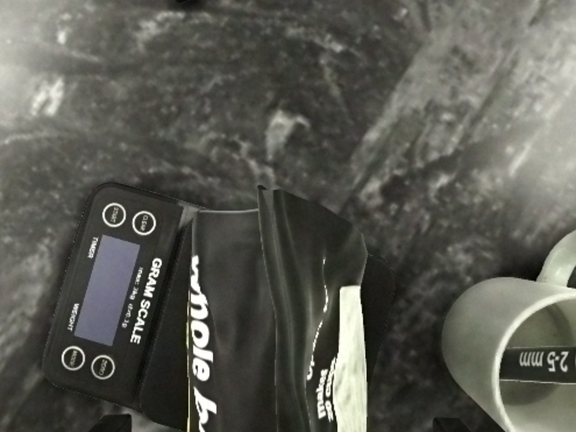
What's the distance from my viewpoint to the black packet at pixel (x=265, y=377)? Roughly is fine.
Approximately 7 inches.
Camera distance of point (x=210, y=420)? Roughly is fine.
It's about 8 inches away.
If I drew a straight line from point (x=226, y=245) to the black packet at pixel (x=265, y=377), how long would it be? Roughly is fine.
Roughly 2 inches.
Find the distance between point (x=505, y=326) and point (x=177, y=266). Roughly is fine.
It's about 7 inches.
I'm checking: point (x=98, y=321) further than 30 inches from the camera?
No.
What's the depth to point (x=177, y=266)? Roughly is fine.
About 13 inches from the camera.
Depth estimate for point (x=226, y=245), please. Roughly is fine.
About 8 inches from the camera.
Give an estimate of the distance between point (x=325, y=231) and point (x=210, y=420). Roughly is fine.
The distance is about 3 inches.
